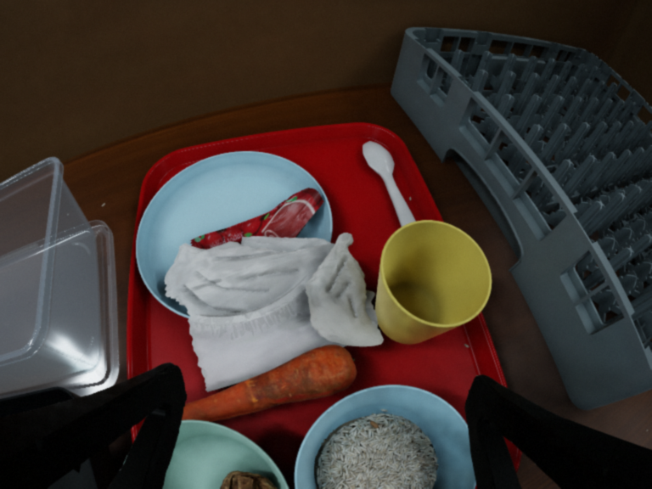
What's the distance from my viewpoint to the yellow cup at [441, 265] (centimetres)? About 24.8 centimetres.
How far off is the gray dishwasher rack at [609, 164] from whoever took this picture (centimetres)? About 28.3 centimetres.
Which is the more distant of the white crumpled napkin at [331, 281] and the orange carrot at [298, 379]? The white crumpled napkin.
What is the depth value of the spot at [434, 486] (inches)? About 7.6 inches.
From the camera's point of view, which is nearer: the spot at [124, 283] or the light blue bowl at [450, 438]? The light blue bowl at [450, 438].
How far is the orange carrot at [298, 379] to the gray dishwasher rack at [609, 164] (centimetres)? About 40.6 centimetres.
